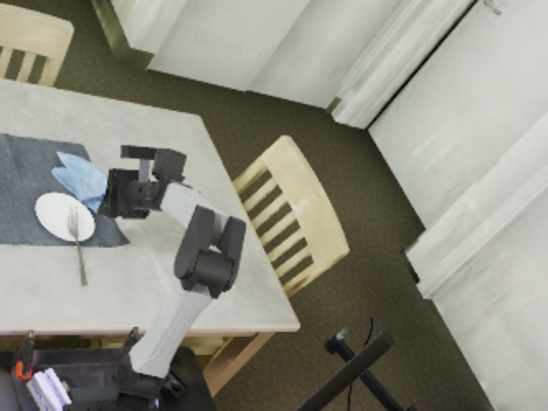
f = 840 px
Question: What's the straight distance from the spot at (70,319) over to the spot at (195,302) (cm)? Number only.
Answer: 41

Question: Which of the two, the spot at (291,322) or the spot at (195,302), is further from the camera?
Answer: spot at (291,322)

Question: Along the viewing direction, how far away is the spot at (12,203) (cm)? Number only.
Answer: 181

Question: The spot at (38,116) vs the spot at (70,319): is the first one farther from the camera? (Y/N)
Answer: Y

